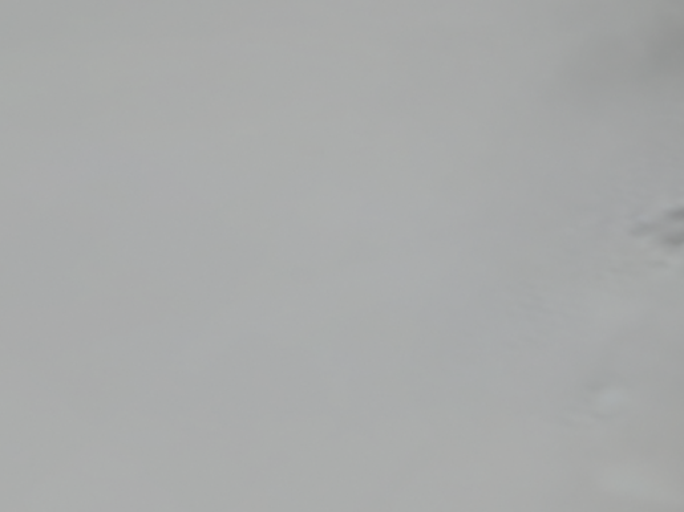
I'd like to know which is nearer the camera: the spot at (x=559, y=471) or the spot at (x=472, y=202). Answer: the spot at (x=559, y=471)
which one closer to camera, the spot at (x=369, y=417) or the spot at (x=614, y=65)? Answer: the spot at (x=369, y=417)
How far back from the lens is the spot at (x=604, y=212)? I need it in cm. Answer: 41.2 cm
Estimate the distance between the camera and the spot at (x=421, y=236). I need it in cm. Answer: 40.3 cm
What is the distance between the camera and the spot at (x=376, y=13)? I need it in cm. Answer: 46.0 cm
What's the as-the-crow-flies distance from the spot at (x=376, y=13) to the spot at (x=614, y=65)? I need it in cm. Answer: 3.8 cm
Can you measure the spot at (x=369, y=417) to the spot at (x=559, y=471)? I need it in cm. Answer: 2.4 cm
